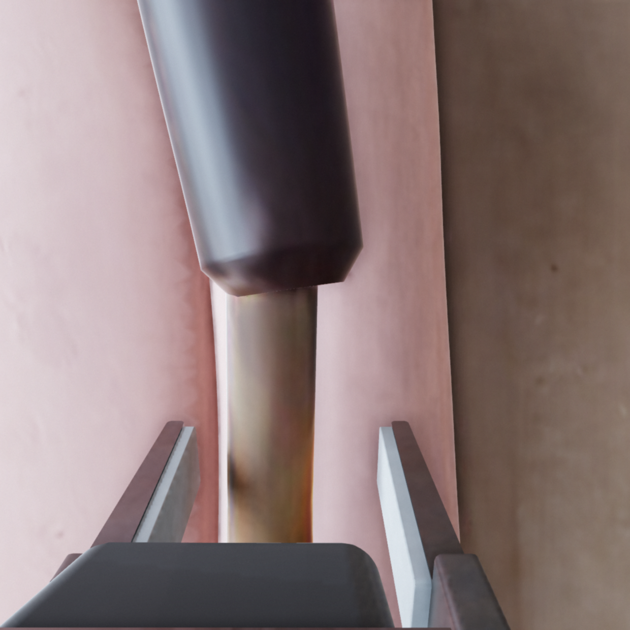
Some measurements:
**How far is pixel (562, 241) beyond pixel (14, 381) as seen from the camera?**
The extra depth of pixel (562, 241) over pixel (14, 381) is 3.4 cm.

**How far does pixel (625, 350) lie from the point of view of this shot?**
Measured from the camera, pixel (625, 350) is 18.7 cm away.

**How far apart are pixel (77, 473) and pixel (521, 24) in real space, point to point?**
From pixel (77, 473) to pixel (521, 24) it is 21.9 cm.

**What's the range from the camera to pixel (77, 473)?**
Pixel (77, 473) lies at roughly 15.4 cm from the camera.

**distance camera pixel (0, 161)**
The estimated depth of pixel (0, 161) from the camera is 15.8 cm.

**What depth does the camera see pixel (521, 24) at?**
Pixel (521, 24) appears at a camera distance of 19.2 cm.

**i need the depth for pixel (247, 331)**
The depth at pixel (247, 331) is 12.1 cm.

